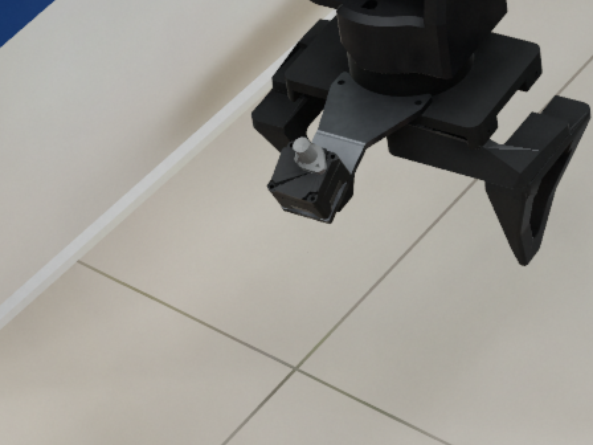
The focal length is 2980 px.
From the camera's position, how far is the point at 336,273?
106.80 inches

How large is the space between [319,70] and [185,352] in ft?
4.28

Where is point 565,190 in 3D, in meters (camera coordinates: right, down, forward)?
(0.250, -0.030, 2.778)

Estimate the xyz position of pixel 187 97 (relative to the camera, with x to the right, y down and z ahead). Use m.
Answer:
(-0.102, -0.117, 2.801)

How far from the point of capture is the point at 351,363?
8.634 ft

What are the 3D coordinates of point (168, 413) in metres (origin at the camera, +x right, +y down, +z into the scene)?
(-0.111, 0.167, 2.598)

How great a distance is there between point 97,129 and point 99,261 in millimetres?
127

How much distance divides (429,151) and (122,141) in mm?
1418

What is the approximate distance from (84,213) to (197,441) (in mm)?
280

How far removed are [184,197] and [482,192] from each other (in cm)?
27.8

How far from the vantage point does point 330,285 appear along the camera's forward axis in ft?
8.87

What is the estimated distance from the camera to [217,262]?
2729mm

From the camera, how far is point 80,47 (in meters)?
2.62

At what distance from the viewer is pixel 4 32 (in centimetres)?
251.8

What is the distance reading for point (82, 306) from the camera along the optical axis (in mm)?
2696

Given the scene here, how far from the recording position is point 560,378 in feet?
8.56

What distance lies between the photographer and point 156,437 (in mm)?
2578
